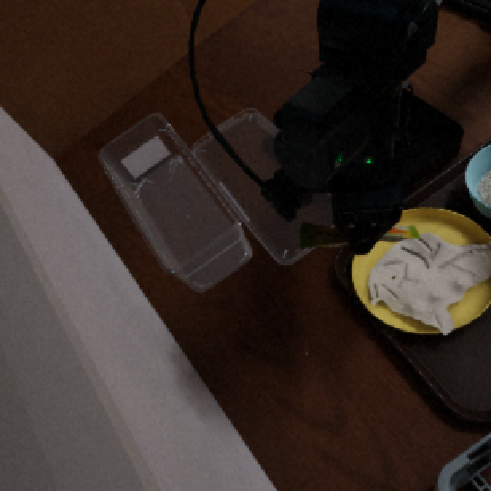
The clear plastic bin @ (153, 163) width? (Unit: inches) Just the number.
5.3
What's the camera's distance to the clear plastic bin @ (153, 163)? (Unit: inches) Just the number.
37.1
